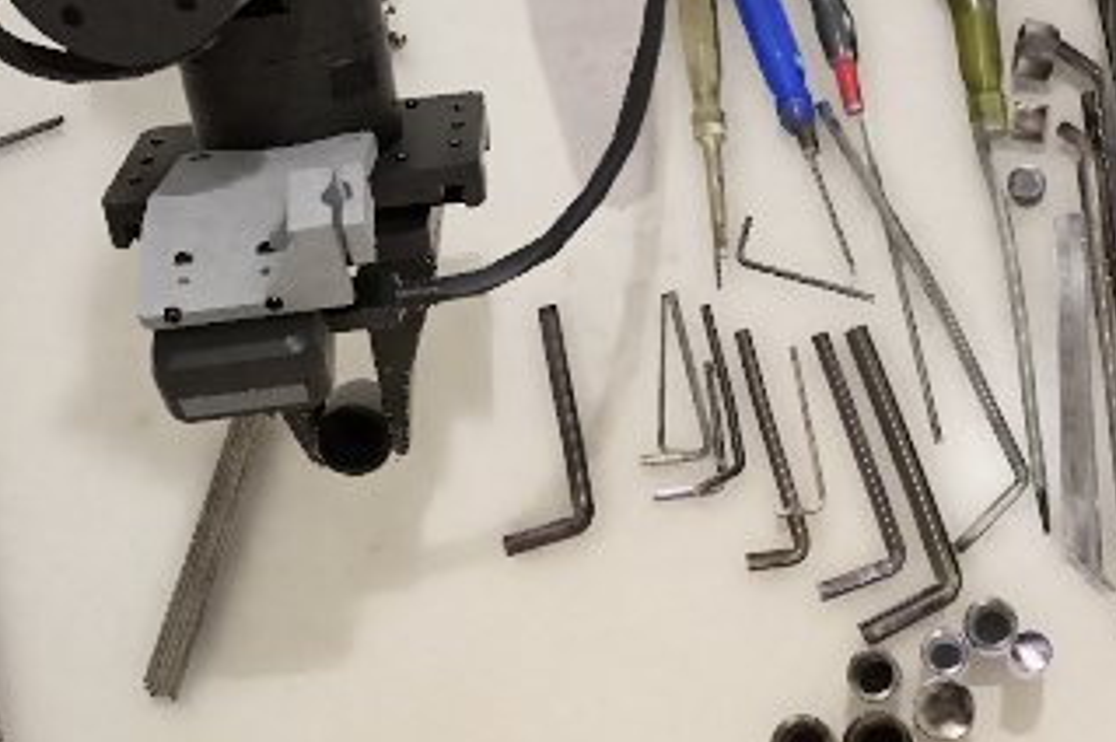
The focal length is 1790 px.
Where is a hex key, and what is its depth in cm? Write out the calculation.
Location: (785, 488)
Opposite edges: (739, 329), (791, 507)
Apparent size = √((791 - 739)² + (507 - 329)²) = 185 px
Actual size ≈ 6.6 cm
Distance = focal length × actual size / apparent size = 1790 × 6.6 / 185 = 63.9 cm
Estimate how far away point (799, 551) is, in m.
0.619
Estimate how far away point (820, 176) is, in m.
0.648
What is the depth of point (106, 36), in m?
0.396
